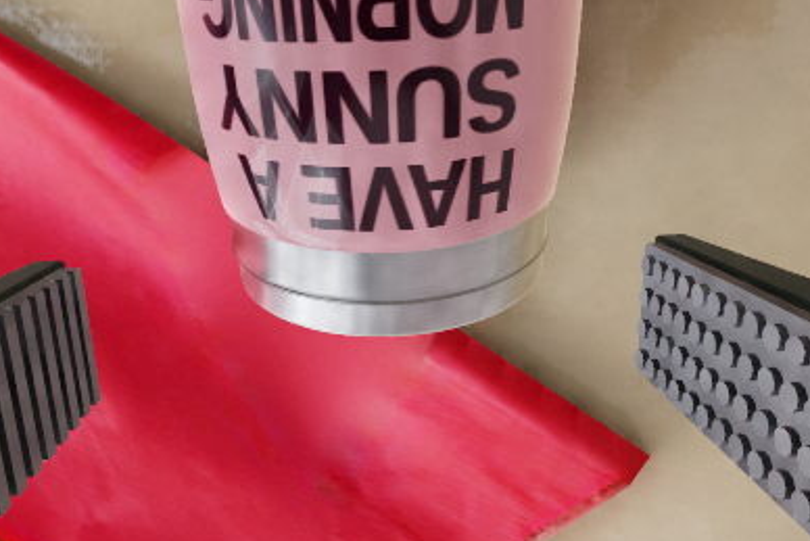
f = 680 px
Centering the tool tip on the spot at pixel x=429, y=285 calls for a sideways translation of 1.3 centimeters to the right.
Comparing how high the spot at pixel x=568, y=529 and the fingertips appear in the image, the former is lower.
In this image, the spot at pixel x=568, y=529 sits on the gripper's right.
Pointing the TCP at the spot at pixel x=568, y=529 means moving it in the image down.
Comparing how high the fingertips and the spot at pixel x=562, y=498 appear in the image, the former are higher.
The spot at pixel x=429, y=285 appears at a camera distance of 13.6 centimeters.
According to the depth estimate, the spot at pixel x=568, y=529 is 26.2 centimeters from the camera.
